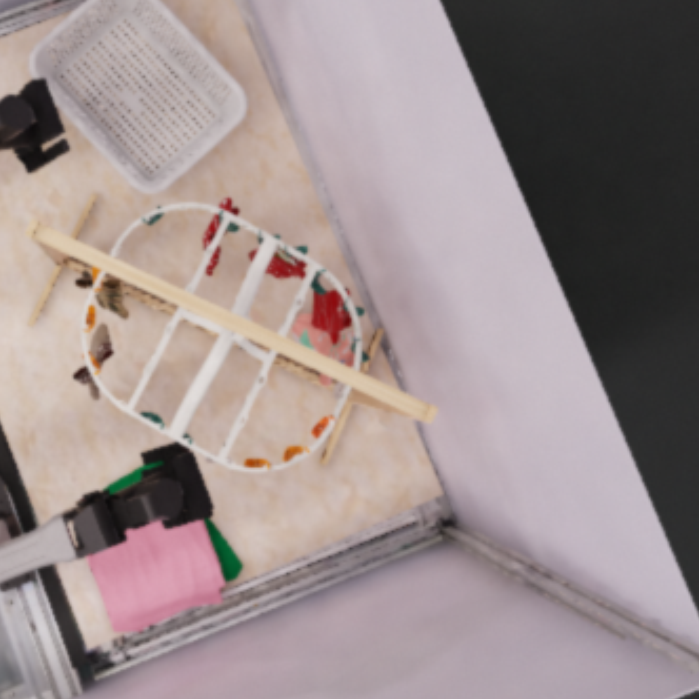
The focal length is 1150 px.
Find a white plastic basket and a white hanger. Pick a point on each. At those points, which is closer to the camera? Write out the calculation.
White plastic basket: at (118, 158), depth ≈ 207.4 cm
White hanger: at (173, 430), depth ≈ 162.5 cm
Compare the depths: 162.5 < 207.4
Closer to the camera: white hanger
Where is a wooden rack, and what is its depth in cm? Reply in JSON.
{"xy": [407, 407], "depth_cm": 153.3}
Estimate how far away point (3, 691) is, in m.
2.04
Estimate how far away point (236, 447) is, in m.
2.11
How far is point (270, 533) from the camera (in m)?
2.09
